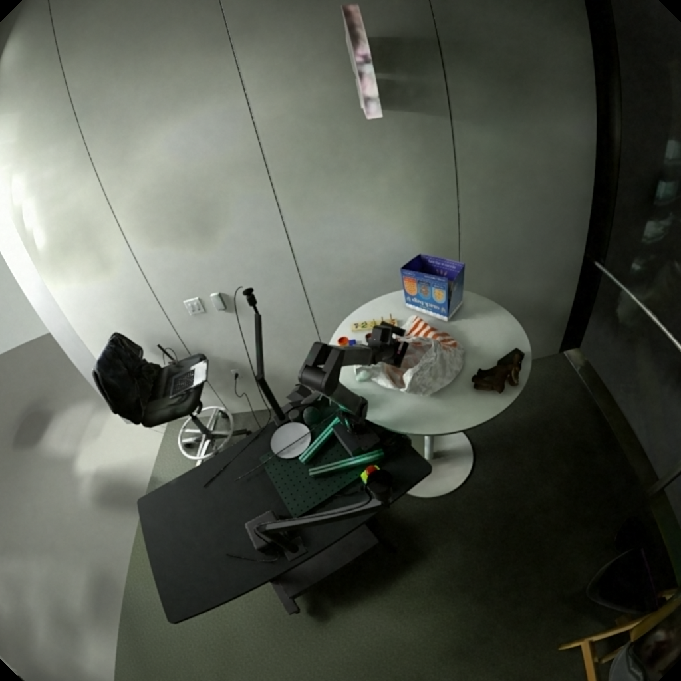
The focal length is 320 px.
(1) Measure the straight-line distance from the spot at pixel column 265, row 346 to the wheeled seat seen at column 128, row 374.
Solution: 98 cm.
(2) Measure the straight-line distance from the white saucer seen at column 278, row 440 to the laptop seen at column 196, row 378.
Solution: 100 cm.
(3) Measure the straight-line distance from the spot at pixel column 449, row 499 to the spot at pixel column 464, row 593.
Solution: 62 cm.
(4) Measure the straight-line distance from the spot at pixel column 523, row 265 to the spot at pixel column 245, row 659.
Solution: 305 cm.
